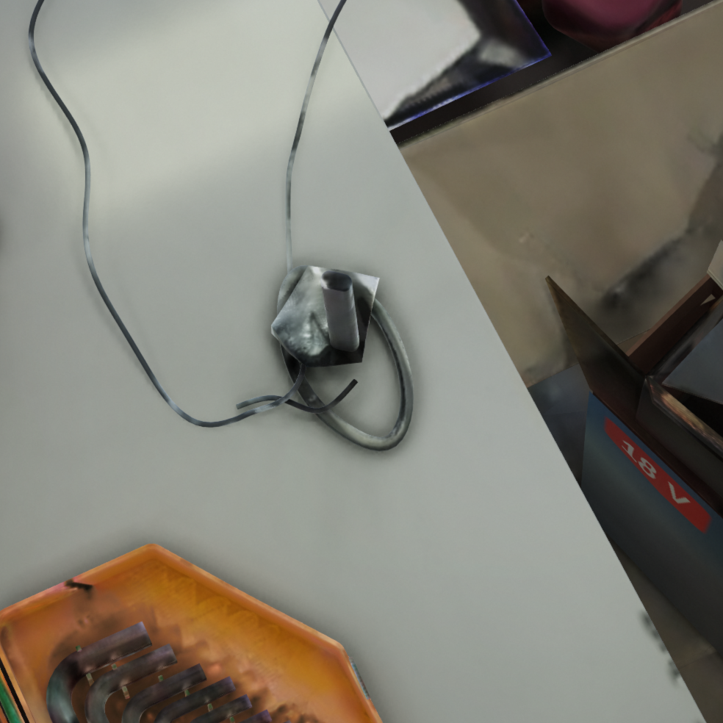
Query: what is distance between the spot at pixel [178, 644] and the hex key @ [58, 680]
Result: about 0.05 meters
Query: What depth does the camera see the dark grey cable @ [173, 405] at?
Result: about 1.28 meters
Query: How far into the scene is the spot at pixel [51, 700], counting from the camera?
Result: about 1.23 meters
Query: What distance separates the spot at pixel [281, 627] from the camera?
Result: about 1.25 meters
